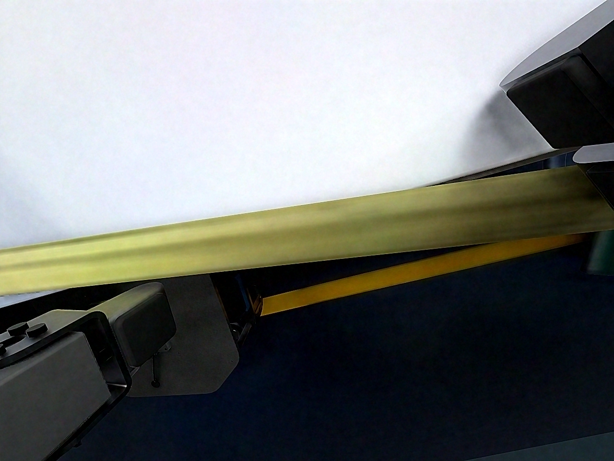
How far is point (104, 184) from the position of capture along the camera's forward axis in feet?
0.294

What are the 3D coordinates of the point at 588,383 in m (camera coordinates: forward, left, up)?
(1.020, -1.312, -0.711)

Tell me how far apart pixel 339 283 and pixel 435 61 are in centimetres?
96.0

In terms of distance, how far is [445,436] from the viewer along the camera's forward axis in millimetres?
1220

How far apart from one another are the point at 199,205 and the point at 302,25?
7.1cm

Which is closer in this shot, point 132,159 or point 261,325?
point 132,159

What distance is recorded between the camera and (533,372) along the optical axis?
1.030 metres

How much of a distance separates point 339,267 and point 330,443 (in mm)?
1203

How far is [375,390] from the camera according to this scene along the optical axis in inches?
45.68

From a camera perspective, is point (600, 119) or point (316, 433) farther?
point (316, 433)

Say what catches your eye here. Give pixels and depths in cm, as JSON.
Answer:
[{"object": "long yellow strip", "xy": [106, 254], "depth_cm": 9.5}]

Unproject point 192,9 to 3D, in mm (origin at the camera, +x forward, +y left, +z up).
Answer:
(68, 36, 68)

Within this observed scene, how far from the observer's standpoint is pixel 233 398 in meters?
1.288

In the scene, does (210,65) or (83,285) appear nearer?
(210,65)

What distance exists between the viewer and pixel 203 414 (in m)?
1.361

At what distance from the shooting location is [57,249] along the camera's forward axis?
9.8 cm

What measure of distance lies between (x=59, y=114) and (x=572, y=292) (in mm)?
1451

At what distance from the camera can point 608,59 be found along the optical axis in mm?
39
